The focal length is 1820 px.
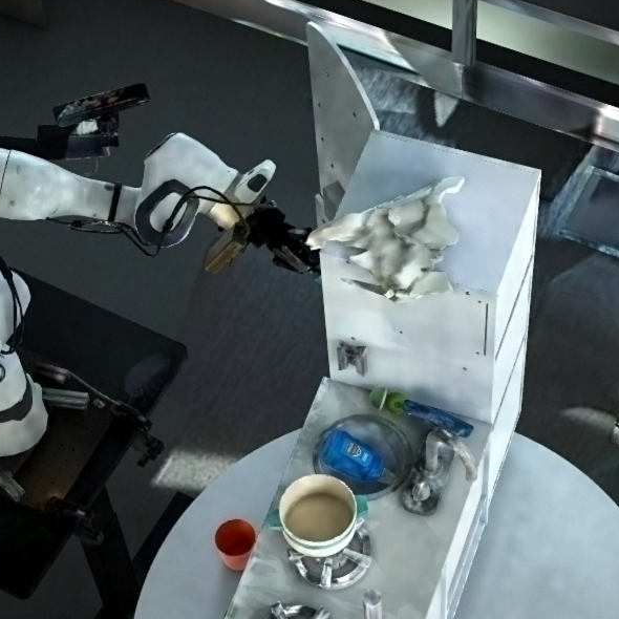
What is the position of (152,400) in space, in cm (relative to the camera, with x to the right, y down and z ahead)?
(-30.7, 17.7, 355.0)

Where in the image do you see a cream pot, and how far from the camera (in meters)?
(329, 511), 2.945 meters

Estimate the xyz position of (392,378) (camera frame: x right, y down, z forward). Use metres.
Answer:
(0.140, 0.115, 3.039)

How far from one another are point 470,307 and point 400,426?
354mm

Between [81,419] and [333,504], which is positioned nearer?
[333,504]

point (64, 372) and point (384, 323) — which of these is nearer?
point (384, 323)

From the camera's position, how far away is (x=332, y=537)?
9.575ft

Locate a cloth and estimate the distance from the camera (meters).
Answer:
(395, 258), 2.742 meters

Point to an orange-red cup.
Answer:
(238, 546)

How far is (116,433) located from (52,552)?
0.883ft

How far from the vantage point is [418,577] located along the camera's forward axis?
290.3cm

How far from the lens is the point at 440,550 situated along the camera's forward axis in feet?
9.60

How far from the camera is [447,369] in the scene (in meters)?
2.96

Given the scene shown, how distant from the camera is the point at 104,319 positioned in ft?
11.99

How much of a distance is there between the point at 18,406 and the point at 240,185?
2.384 ft

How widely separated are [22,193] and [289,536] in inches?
27.02

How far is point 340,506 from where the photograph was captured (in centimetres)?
294.9

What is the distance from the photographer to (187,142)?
2.90 m

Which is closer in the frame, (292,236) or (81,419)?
(292,236)

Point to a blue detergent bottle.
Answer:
(367, 465)

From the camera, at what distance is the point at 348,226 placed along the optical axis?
2776mm
